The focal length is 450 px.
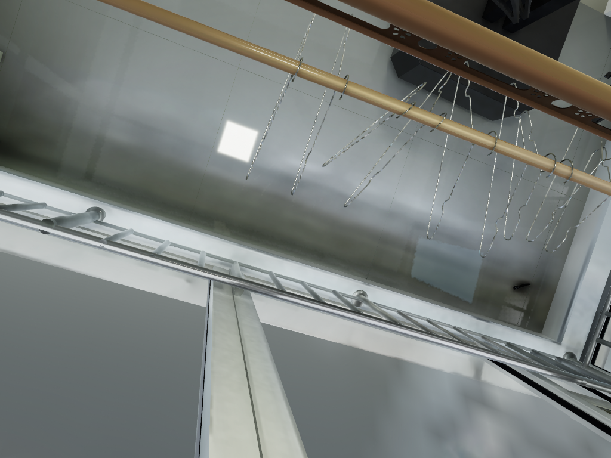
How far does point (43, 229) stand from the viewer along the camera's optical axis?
116.4 cm

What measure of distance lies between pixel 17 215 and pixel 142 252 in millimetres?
320

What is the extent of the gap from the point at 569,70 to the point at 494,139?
1.028 feet

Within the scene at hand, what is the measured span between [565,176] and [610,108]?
35.3 cm

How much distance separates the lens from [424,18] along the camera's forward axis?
49.8 cm

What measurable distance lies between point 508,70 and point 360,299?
1330mm

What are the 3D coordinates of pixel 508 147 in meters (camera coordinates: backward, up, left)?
(-0.851, 0.155, -0.382)

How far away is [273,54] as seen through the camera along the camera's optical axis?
0.762m

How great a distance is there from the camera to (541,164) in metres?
0.869

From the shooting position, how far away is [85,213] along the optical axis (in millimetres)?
1471

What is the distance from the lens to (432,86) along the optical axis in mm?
1877

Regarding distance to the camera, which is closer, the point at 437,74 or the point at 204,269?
the point at 204,269

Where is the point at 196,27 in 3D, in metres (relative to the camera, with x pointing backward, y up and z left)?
(-0.736, 0.329, 0.179)

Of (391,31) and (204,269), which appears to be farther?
(204,269)

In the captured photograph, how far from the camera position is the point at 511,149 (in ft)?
2.798

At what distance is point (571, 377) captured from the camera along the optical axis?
1514 millimetres

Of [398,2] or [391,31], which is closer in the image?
[398,2]

